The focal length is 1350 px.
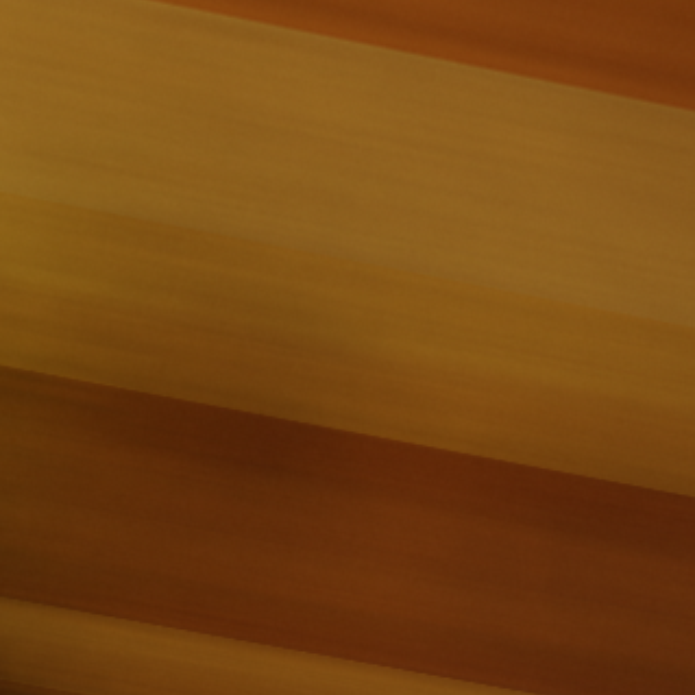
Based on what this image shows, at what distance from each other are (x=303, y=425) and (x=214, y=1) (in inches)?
2.53

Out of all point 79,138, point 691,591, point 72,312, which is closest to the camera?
point 79,138

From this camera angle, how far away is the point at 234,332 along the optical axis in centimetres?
16.8

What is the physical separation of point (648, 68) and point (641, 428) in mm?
55

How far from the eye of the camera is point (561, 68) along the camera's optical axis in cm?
13.5

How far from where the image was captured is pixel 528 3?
0.427 ft

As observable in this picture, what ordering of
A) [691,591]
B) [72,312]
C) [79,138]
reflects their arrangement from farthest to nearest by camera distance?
[691,591] → [72,312] → [79,138]

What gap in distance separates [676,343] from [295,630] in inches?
3.46

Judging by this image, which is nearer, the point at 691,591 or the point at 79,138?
the point at 79,138

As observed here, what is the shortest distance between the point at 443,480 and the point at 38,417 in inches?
2.21

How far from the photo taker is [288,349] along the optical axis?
0.17m

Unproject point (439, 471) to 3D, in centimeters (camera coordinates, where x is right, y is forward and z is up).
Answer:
(1.2, 18.4, -1.7)

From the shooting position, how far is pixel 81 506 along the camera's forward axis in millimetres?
199

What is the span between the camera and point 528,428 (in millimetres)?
175

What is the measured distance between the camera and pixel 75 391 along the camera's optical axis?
0.18 metres

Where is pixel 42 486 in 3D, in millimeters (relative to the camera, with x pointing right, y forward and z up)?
(-45, 196, -20)

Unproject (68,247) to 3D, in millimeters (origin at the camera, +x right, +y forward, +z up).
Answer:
(-33, 160, 12)

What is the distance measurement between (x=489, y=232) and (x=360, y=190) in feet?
0.05

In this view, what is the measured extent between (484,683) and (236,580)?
4.8cm

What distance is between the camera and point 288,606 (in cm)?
21.4

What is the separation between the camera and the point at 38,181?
0.15 meters

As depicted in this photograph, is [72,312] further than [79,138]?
Yes

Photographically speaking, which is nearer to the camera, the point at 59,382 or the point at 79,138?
the point at 79,138
